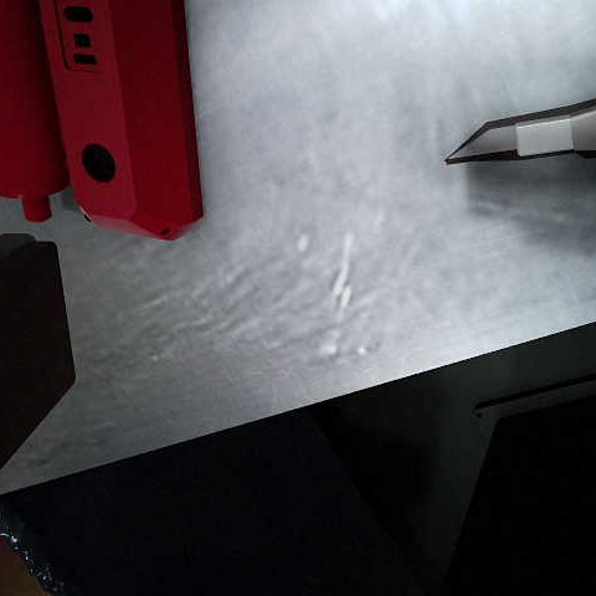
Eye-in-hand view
The spot at <181, 4>: still ahead of the fingertips after they advance 93 mm in the direction they face? Reply YES or NO.
YES
From the wrist cam's point of view, where is the spot at <181, 4> relative to the gripper's aim, horizontally and vertically? Report lengths in mm. Count right and down as positive.
[-55, -40]
How far would the fingers have to move in a straight line to touch the spot at <68, 10>? Report lengths in mm.
166
